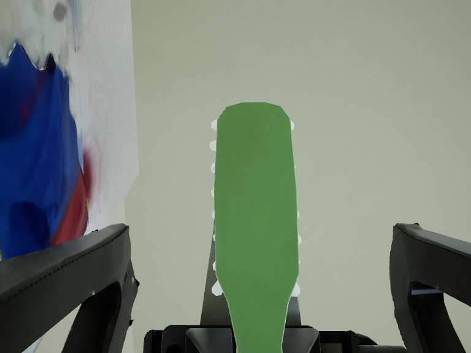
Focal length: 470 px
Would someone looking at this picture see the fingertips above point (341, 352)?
Yes.
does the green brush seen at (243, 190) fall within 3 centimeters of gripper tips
no
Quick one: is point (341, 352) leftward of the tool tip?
no
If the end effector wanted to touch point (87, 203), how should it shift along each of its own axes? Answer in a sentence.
Shift 14.7 centimeters left, 14.7 centimeters down and 31.6 centimeters forward.
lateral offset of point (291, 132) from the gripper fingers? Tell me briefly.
Probably 1.2 centimeters right.
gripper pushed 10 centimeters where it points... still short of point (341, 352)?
no
